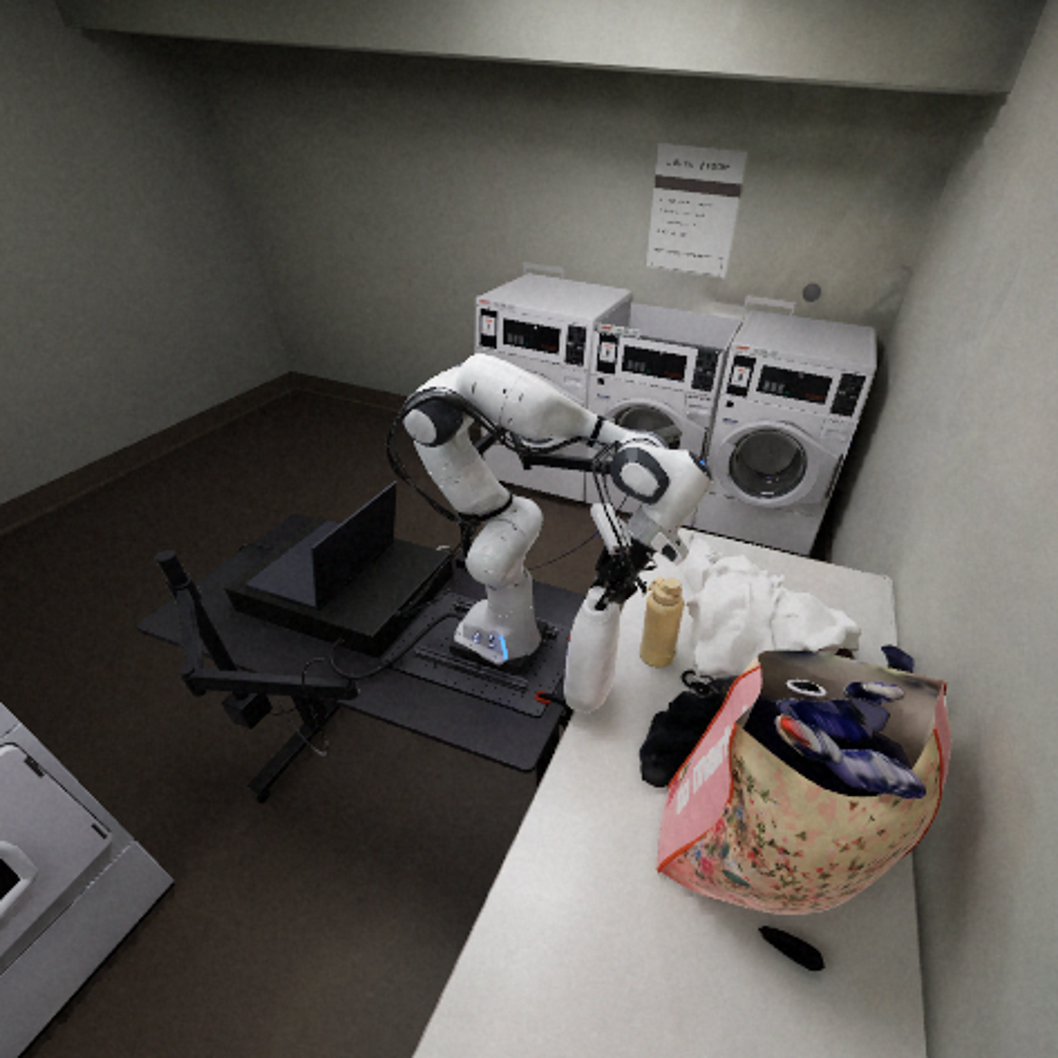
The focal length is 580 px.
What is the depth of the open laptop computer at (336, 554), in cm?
152.5
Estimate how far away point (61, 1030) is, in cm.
156.4
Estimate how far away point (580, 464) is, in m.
1.574
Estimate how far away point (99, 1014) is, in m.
1.594
